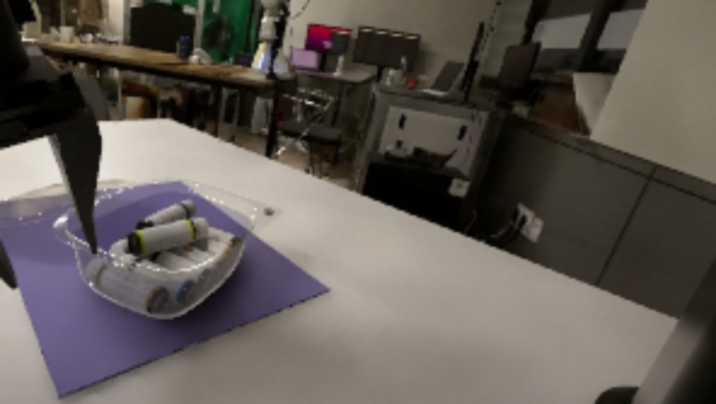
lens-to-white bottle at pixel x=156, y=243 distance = 34cm
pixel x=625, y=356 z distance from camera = 48cm
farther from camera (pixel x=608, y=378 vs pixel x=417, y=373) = pixel x=608, y=378
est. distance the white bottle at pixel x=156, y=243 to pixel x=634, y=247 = 166cm
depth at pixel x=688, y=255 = 143cm
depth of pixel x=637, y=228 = 163cm
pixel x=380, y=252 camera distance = 55cm
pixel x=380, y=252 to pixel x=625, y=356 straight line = 25cm
